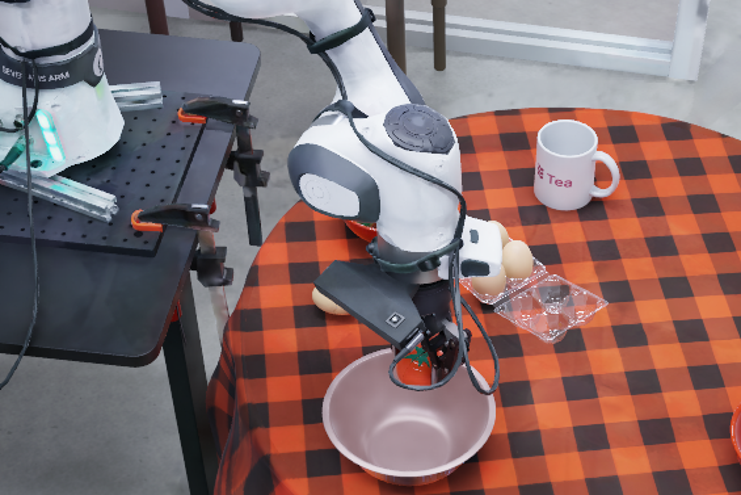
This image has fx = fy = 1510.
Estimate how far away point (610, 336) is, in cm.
194.9
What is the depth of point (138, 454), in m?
2.73
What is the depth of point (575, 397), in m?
1.88
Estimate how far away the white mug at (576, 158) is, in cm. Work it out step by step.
Actual size: about 12.1 cm
Edges: (576, 120), (576, 208)
Apparent size = 208 - 120 = 88 px
Depth = focal length * actual size / apparent size = 1510 * 12.1 / 88 = 207.6 cm
